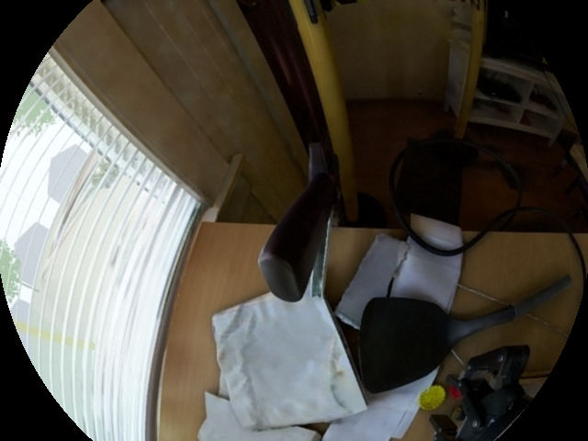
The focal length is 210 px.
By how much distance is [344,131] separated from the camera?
1.739 feet

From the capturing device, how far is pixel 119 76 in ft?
0.58

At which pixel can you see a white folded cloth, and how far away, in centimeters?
[266, 345], 20.4 centimeters

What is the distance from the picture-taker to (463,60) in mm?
662

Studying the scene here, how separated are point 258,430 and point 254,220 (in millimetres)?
538

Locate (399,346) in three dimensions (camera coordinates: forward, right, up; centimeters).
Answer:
(15.3, 10.0, -12.1)

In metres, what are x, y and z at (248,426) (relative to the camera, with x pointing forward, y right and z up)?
(0.155, -0.055, -0.251)

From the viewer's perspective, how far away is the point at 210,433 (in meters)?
0.15

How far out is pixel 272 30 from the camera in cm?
62.3

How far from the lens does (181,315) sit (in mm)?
281

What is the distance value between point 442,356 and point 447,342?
0.054ft

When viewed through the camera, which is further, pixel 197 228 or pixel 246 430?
pixel 197 228

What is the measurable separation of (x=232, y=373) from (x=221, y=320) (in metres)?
0.07

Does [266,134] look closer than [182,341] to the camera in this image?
No

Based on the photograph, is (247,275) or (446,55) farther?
(446,55)

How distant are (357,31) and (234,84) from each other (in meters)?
1.23

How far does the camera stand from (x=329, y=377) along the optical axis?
0.16 m

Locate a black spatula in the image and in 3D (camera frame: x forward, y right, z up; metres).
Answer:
(400, 348), at (0.151, 0.101, -0.122)

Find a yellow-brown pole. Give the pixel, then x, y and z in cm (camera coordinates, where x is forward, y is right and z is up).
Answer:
(470, 87), at (61.9, 91.5, 68.7)

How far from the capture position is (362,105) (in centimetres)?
148.6
